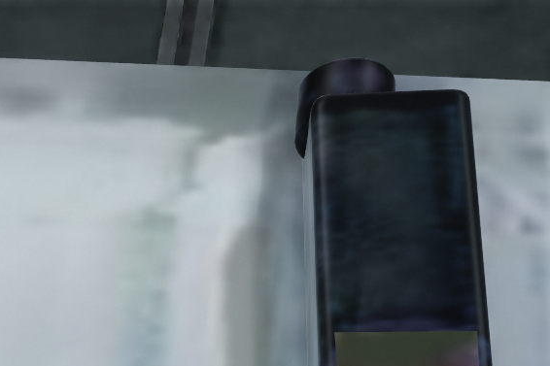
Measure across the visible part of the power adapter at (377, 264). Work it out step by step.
Real size ~ 4.9 cm
Edge pixels: (305, 268), (483, 260)
Size in pixels = sqrt((483 - 305)**2 + (268 - 260)**2) = 178 px
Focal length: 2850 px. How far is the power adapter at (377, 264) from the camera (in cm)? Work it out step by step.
Distance = focal length * real size / size in pixels = 2850 * 4.9 / 178 = 78.5 cm
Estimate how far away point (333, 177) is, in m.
0.76
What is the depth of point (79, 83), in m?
0.83
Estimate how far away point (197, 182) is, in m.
0.80
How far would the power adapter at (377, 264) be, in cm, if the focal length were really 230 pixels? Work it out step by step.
Distance = focal length * real size / size in pixels = 230 * 4.9 / 178 = 6.3 cm
